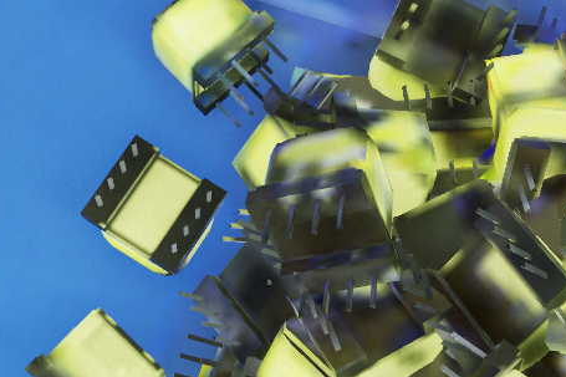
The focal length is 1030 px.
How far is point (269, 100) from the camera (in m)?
0.183
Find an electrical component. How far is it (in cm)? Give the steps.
Location: (351, 204)
Edges: (305, 135), (339, 290)
Size in the image = √((339 - 305)² + (290 - 135)²) = 159 px
Real size ≈ 2.4 cm
Distance from the camera = focal length · real size / size in the image = 1030 · 2.4 / 159 = 15.5 cm
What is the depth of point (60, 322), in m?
0.188
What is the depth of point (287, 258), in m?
0.154
